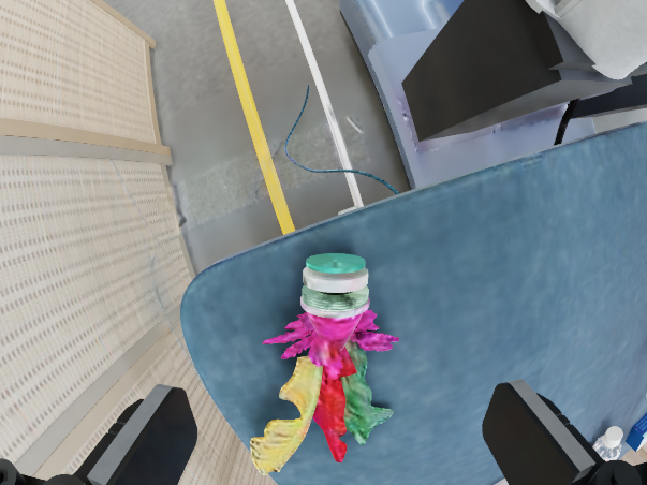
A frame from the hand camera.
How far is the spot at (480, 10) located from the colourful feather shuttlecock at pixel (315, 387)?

Approximately 40.1 centimeters

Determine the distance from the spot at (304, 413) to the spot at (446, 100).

Approximately 45.6 centimeters

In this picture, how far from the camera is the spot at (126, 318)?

Approximately 54.5 centimeters

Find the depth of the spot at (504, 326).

Approximately 20.1 centimeters

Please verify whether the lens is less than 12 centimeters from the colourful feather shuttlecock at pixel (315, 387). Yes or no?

No

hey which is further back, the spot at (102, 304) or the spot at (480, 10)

The spot at (102, 304)

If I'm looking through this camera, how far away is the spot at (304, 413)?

Approximately 18.1 centimeters

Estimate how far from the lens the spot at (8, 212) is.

Approximately 27.6 centimeters

